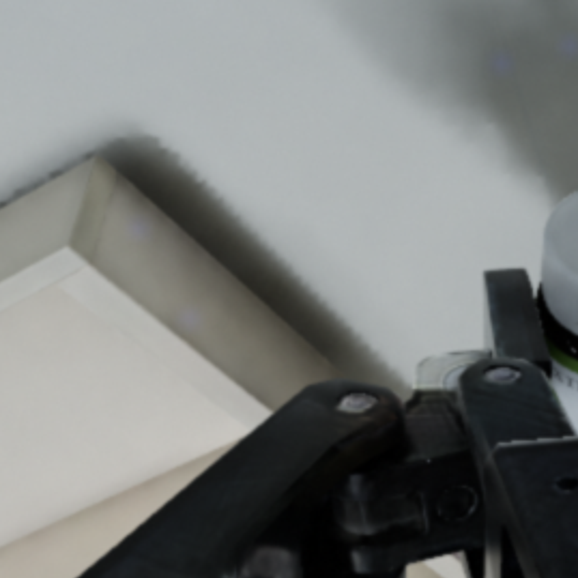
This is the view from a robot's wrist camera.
[request] Which is more close to camera, the spot at pixel (155, 529) or the spot at pixel (327, 529)?
[reply] the spot at pixel (155, 529)
[request] Which sits closer to the camera, the spot at pixel (506, 405) or the spot at pixel (452, 67), in this frame?
[reply] the spot at pixel (506, 405)
[request] What depth would a depth sensor at the camera report for the spot at pixel (512, 37) in cm?
[reply] 17.3 cm
[request] How far do you reckon the spot at pixel (327, 529) is from the spot at pixel (512, 37) in cm?
[reply] 9.6 cm
[request] How much distance separates the camera from the spot at pixel (407, 383) in cm?
[reply] 24.3 cm
[request] How far away from the viewer does the spot at pixel (7, 344) sit in cm?
[reply] 21.9 cm
